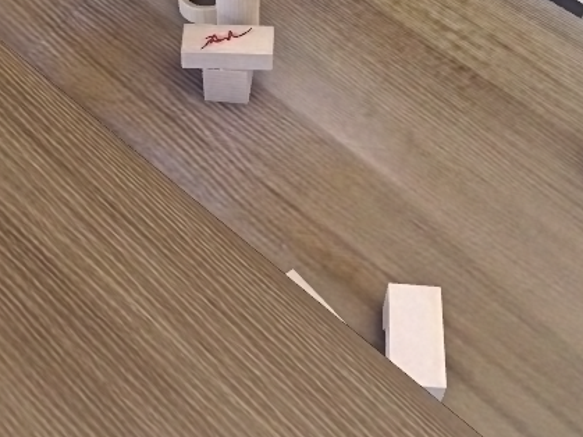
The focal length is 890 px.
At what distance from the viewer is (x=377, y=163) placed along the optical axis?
23.13 inches

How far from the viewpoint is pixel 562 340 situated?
0.51 meters

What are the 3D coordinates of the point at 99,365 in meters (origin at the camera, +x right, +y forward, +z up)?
(-0.075, 0.350, -0.057)

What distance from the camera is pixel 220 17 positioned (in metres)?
0.61

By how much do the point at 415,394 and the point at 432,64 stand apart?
35.4cm

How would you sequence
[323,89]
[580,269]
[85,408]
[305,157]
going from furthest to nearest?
[323,89]
[305,157]
[580,269]
[85,408]

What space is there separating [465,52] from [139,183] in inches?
13.27

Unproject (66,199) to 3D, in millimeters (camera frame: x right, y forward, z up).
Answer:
(-101, 398, 8)

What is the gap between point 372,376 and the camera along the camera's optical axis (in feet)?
1.15

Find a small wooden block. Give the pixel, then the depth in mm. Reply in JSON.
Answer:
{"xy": [235, 91], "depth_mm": 605}

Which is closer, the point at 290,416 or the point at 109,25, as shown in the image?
the point at 290,416

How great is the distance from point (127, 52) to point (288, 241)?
20.3cm

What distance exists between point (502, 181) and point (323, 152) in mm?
119

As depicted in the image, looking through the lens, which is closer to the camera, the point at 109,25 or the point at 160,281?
the point at 160,281

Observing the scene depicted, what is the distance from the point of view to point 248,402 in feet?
1.12

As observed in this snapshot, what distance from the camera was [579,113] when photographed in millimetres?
622

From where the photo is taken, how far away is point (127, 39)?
65.1 centimetres

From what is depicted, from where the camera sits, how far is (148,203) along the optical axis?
39.8cm

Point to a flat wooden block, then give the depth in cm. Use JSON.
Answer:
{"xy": [201, 41], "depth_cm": 58.5}
